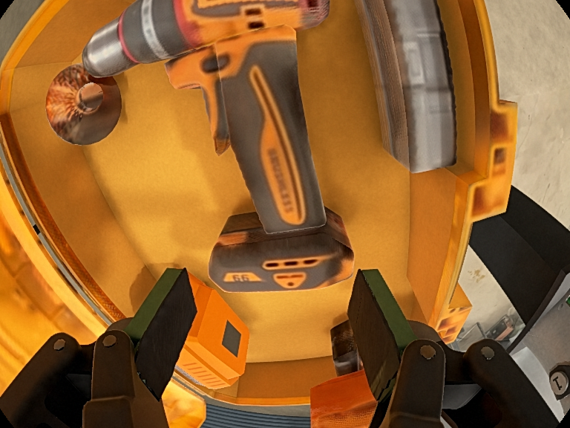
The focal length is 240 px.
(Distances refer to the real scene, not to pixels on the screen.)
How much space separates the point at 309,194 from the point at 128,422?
12.9 centimetres

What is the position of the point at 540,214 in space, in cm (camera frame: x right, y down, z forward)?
(52.1, 0.1, 28.2)

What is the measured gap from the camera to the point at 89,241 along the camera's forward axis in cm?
16.8

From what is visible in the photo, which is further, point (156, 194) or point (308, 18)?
point (156, 194)

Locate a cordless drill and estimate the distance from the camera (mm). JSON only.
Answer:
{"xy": [279, 159], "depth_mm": 123}

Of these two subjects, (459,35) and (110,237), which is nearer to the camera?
(459,35)

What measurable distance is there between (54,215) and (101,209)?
0.057 meters

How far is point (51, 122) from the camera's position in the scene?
96 mm

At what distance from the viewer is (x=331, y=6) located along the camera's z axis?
11.6cm

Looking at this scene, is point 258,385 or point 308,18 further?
point 258,385

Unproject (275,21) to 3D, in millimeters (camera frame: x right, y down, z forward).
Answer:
(-5, -94, 90)

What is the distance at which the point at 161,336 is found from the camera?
0.061m

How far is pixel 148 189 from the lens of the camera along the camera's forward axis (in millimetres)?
191

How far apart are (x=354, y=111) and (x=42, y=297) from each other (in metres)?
0.331

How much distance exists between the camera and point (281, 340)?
0.306 meters

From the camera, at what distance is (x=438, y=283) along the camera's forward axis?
152mm

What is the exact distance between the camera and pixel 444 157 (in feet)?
0.358

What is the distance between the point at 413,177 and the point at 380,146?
3.7cm
